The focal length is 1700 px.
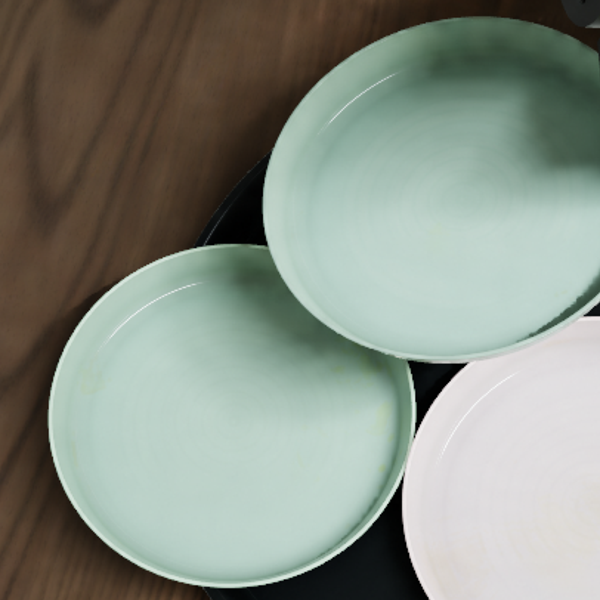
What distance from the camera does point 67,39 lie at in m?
1.02

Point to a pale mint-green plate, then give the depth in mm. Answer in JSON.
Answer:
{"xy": [525, 198], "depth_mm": 794}

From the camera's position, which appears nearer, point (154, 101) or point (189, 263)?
point (189, 263)

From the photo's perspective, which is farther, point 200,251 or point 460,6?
point 460,6

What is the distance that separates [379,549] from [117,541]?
0.13 metres

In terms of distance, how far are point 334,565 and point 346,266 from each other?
0.16m

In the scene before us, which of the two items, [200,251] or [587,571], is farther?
[200,251]

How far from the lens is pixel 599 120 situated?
805 mm

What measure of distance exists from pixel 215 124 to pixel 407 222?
20.6 cm

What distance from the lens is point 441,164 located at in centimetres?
81.3

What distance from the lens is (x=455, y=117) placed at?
824 millimetres

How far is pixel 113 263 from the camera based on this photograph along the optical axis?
952 millimetres

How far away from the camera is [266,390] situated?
2.888 feet

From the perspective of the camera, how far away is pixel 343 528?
849 millimetres

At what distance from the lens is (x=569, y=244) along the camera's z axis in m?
0.78

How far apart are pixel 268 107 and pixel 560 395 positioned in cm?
24.5

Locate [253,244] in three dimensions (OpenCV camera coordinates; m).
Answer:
(-0.025, -0.030, 0.933)

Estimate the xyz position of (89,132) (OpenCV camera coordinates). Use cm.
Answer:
(-12.2, -9.7, 99.0)
